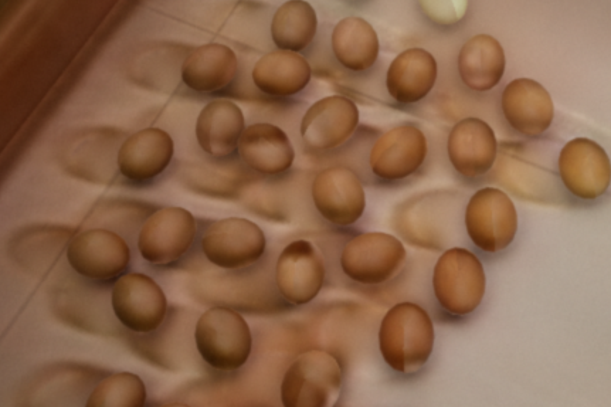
Operator: Judging by the image, how wide do you think the brown egg at column 416, row 339 is? Tell me briefly.
Robot: 41 mm wide.
Operator: What's the range from the camera to the brown egg at column 416, row 339? Tell me briefly.
Robot: That's 675 mm.
